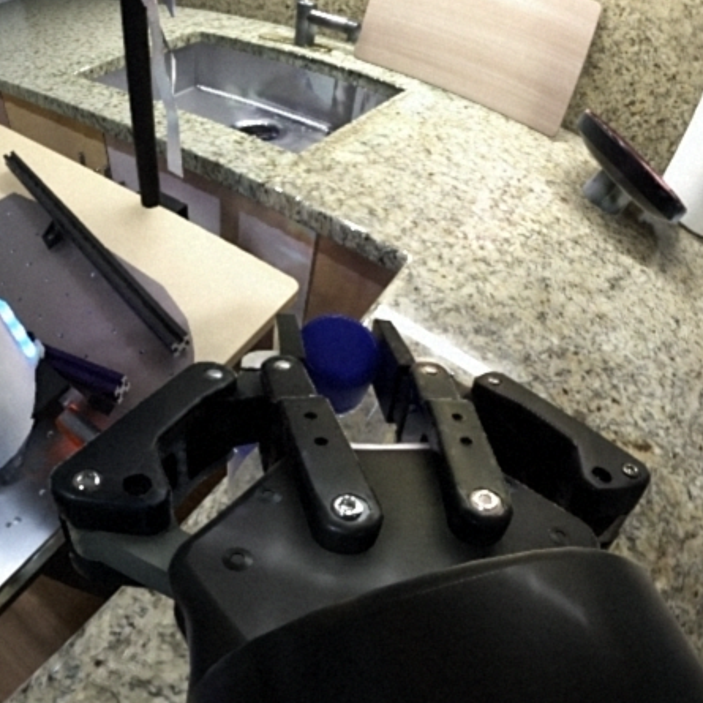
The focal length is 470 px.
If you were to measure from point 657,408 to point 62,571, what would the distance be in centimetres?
68.6

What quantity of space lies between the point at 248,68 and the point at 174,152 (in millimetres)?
648

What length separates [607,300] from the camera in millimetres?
527

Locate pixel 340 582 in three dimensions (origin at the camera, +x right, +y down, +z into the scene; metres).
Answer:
(0.000, 0.036, 0.068)

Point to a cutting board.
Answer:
(530,40)

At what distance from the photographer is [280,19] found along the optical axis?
98.2 cm

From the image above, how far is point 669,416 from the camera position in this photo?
0.438m

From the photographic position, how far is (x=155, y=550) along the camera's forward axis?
0.240 feet

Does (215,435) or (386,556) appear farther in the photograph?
(215,435)

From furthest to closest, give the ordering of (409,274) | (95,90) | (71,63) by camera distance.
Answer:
(71,63) → (95,90) → (409,274)

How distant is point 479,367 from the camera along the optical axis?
424mm

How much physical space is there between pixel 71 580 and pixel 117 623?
0.314 meters

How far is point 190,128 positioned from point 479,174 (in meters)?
0.428

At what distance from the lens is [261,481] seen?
0.290 ft

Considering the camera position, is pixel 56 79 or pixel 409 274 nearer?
pixel 409 274

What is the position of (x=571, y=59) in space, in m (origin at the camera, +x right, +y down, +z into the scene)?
(0.447, -0.530, 0.709)

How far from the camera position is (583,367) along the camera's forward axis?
452 mm

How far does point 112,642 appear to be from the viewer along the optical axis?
0.232 m
